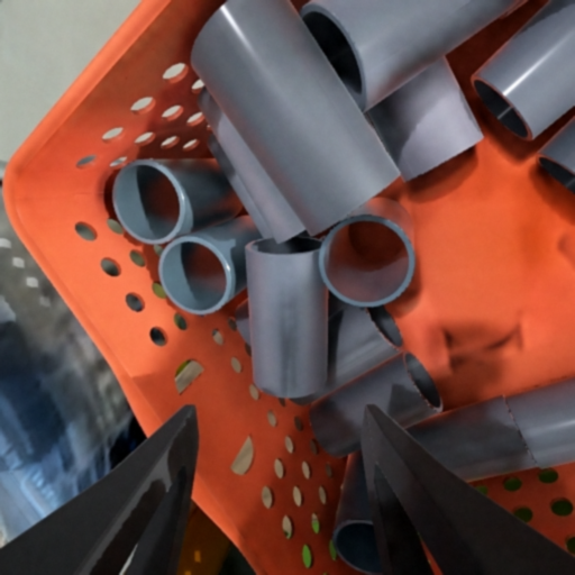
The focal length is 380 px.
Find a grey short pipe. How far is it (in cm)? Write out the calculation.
Position in the image: (284, 343)
Edges: (249, 319), (327, 315)
Size in the image = √((327 - 249)² + (319 - 315)²) = 78 px
Real size ≈ 2.9 cm
Depth = focal length × real size / size in the image = 380 × 2.9 / 78 = 14.1 cm
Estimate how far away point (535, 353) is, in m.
0.170
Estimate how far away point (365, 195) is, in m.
0.096
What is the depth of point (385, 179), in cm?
9.7
